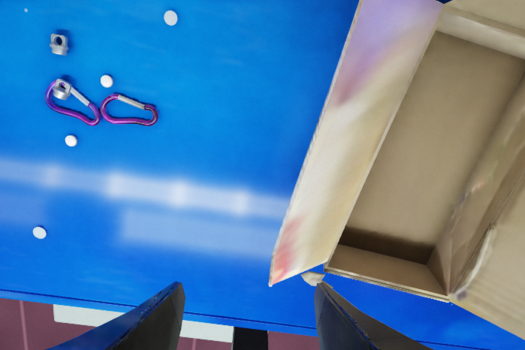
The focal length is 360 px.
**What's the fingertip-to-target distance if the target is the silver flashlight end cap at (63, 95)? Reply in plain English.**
The straight-line distance between the gripper tips and the silver flashlight end cap at (63, 95) is 24.2 centimeters.

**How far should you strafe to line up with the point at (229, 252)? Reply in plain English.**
The lateral shift required before the jaws line up with the point at (229, 252) is 2.7 centimeters to the left.

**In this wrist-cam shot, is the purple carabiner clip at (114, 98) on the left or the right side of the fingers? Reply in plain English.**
To center on the purple carabiner clip at (114, 98), the arm must translate left.

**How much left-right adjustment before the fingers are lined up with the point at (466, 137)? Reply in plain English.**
The off-center distance of the point at (466, 137) from the gripper centerline is 17.6 centimeters to the right.

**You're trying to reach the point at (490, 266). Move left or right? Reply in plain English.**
Relative to the end effector, the point at (490, 266) falls on the right.

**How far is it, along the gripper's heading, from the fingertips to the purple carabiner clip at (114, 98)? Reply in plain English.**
Moving straight along its axis, the tool tip reaches the level of the purple carabiner clip at (114, 98) after 19.1 centimeters.

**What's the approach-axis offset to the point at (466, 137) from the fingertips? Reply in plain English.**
In the gripper's forward direction, the gap from the tips to the point at (466, 137) measures 18.0 centimeters.

